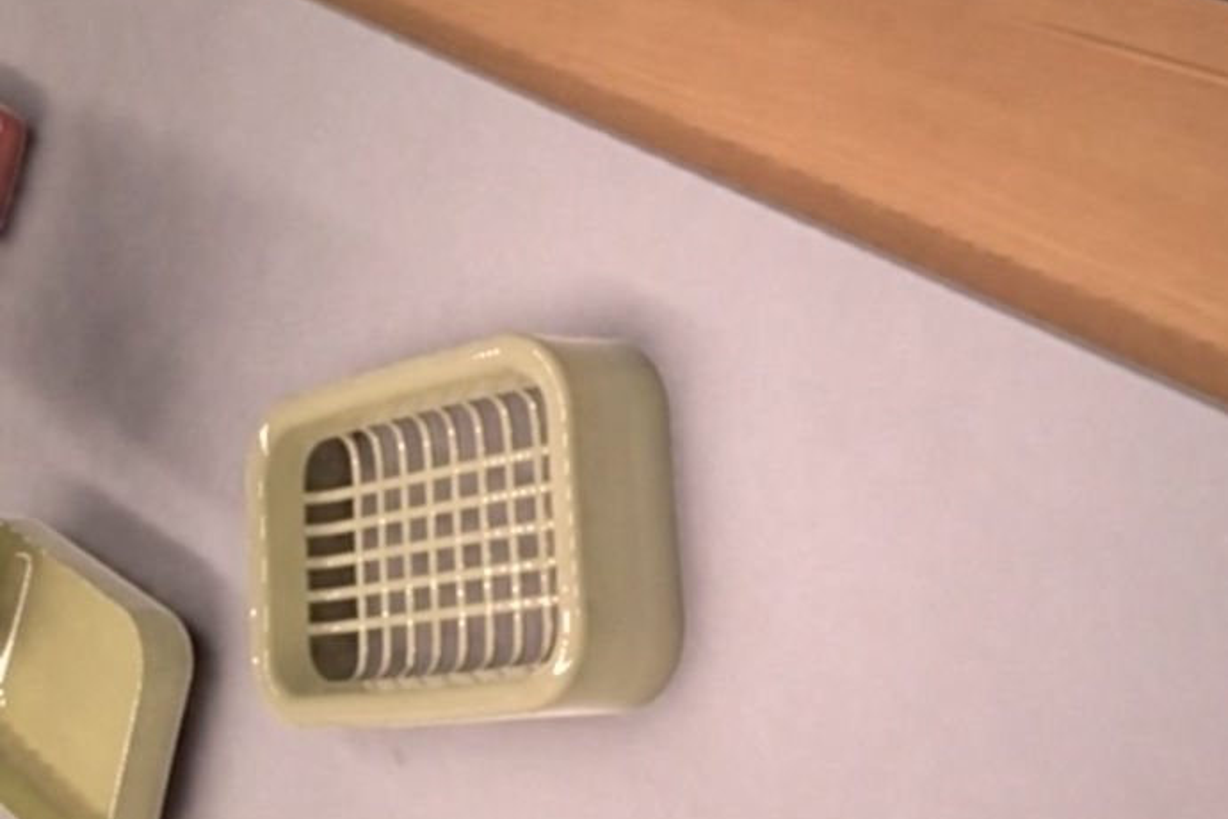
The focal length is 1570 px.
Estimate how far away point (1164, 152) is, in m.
0.31
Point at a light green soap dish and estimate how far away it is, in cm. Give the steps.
Location: (602, 542)
Endpoints: (450, 349), (473, 720)
Span in the image = √((473 − 450)² + (720 − 349)²) = 372 px
Real span ≈ 8.6 cm
Distance from the camera = focal length × real span / span in the image = 1570 × 8.6 / 372 = 36.3 cm
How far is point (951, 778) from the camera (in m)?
0.31
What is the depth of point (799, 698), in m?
0.34
